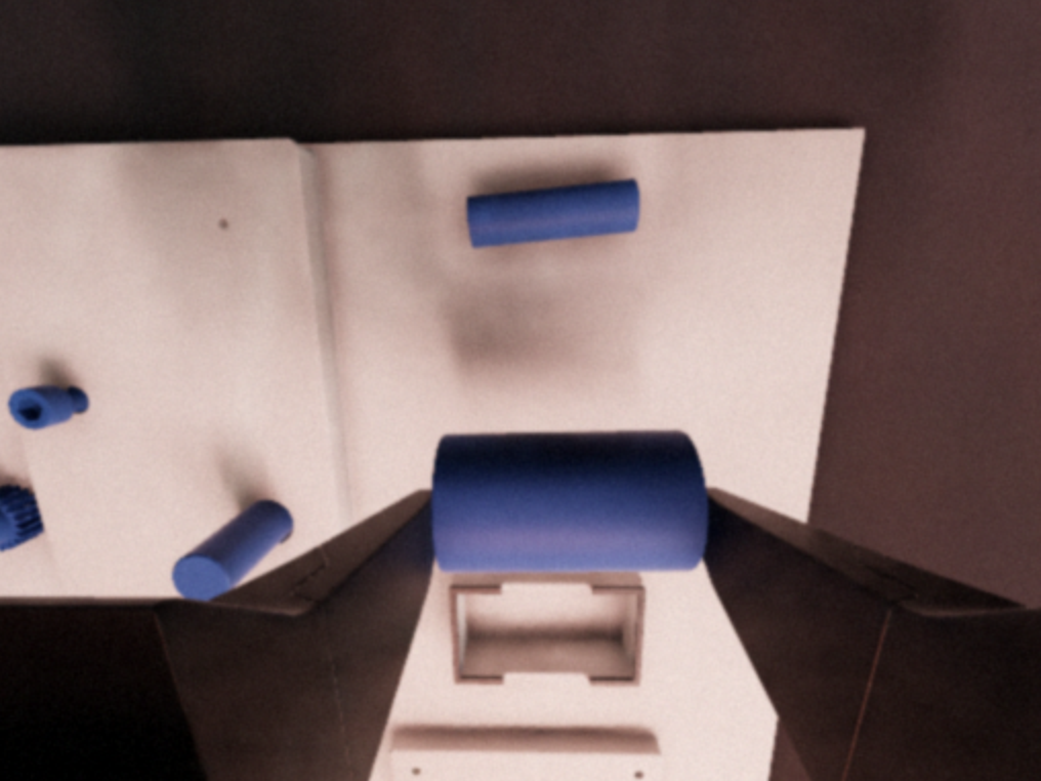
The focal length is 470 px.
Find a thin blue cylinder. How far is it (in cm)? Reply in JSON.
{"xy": [550, 212], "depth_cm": 13.5}
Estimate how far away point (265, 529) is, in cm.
14.9
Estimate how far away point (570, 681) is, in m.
0.191
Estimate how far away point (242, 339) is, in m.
0.148
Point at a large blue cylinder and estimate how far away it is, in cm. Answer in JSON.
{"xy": [478, 515], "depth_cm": 9.9}
